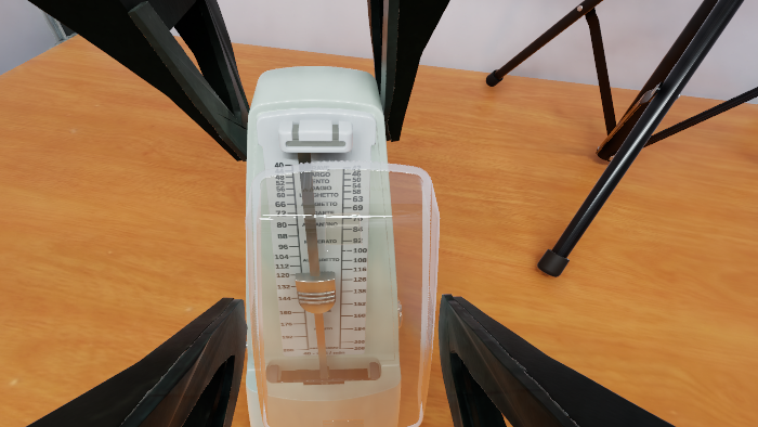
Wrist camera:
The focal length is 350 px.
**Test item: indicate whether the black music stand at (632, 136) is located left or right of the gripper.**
Right.

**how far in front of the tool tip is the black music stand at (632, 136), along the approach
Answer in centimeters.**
Approximately 18.5 cm.

